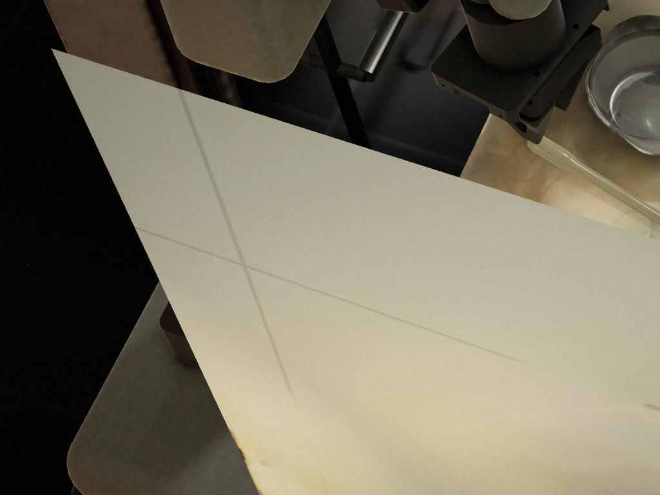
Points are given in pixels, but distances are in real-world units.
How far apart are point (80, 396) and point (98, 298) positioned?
130 millimetres

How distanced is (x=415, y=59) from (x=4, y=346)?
2.065 feet

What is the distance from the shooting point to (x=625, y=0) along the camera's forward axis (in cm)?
120.8

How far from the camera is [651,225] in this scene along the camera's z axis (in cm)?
111.9

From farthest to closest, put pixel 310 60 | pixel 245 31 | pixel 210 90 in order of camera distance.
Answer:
pixel 310 60
pixel 210 90
pixel 245 31

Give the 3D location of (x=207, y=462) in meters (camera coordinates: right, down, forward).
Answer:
(-0.124, 0.218, 1.728)

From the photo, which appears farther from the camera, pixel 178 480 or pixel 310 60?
pixel 310 60

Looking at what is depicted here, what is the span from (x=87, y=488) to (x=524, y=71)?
2.936 feet

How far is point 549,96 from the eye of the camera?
1039 mm

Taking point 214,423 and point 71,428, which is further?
point 71,428

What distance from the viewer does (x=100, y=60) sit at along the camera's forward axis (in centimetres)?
132.7

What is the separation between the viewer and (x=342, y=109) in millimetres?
1985

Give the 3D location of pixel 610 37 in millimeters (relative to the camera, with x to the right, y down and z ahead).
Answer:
(190, -143, 1160)

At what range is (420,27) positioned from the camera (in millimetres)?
2204

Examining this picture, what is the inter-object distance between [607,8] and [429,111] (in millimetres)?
1097

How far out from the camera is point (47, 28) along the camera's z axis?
2.283 meters

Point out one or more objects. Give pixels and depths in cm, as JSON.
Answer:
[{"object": "thin plastic dropper", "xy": [588, 174], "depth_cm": 113.3}]

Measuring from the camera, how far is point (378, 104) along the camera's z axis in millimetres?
2155
